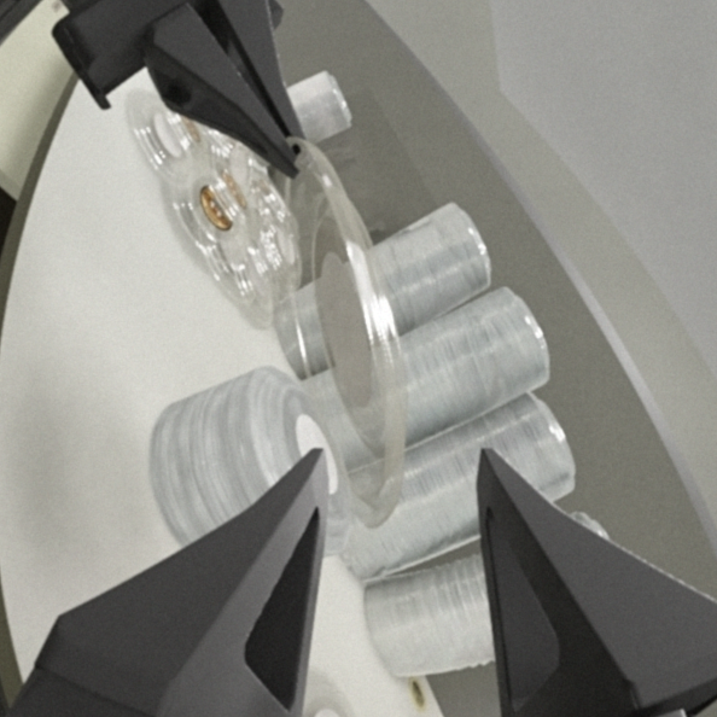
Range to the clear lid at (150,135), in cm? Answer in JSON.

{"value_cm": 42.1}

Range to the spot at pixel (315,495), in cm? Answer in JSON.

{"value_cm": 9.5}

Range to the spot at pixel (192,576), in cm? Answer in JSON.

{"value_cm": 5.4}

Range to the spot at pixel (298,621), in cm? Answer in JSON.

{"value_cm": 8.4}

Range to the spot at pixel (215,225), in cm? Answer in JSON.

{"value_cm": 49.2}

